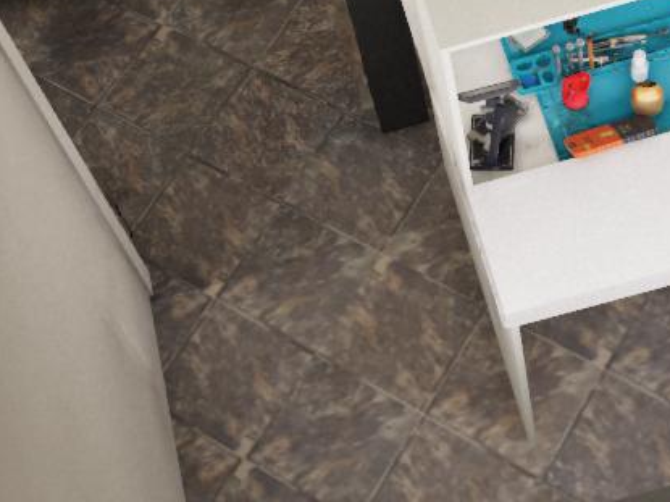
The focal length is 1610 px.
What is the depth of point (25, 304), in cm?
300.6
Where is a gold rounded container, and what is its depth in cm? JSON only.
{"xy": [640, 94], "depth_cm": 350.3}
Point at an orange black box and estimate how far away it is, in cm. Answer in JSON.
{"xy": [633, 125], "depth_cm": 349.2}
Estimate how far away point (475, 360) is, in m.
4.173
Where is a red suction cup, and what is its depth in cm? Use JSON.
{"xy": [569, 94], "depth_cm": 358.1}
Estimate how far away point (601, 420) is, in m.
4.030
